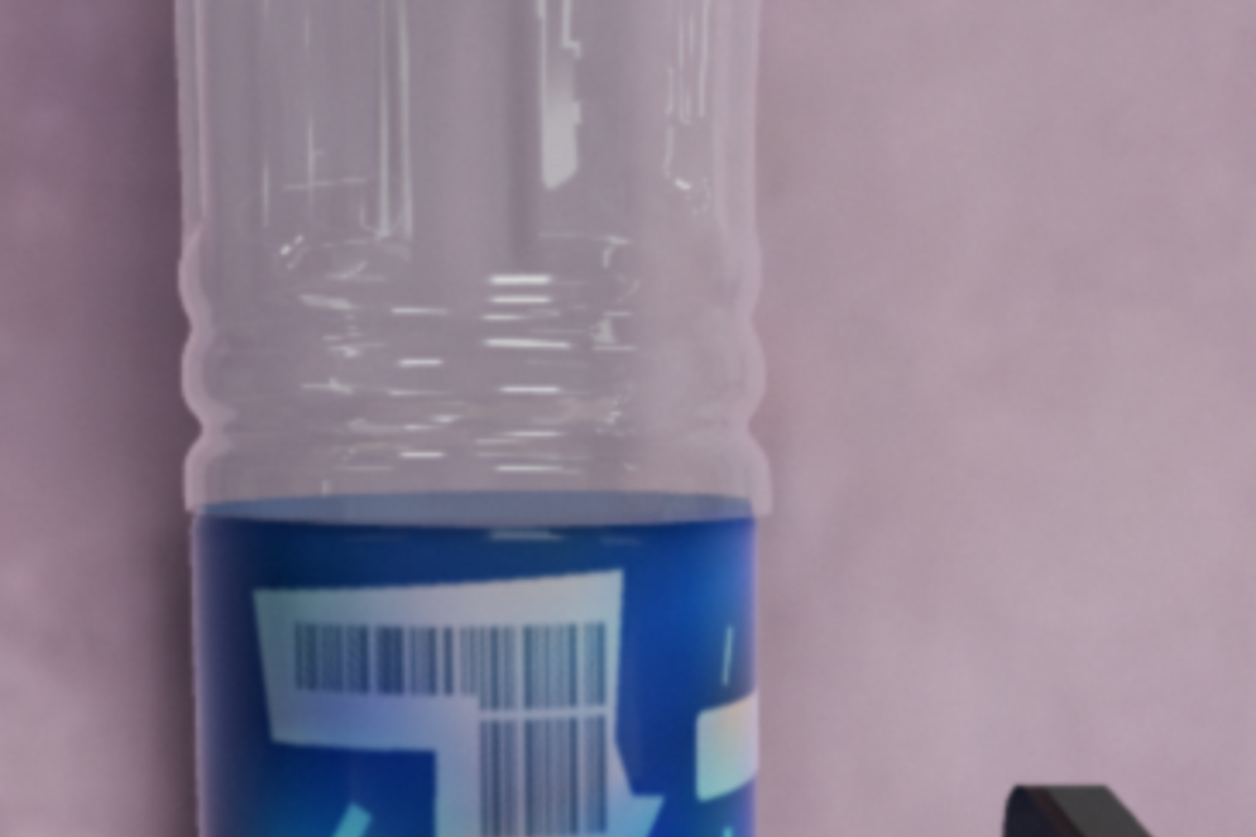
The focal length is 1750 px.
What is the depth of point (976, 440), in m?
0.23
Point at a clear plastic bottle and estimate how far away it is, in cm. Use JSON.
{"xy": [468, 15], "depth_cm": 16.2}
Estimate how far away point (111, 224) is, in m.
0.23
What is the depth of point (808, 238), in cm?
22.4
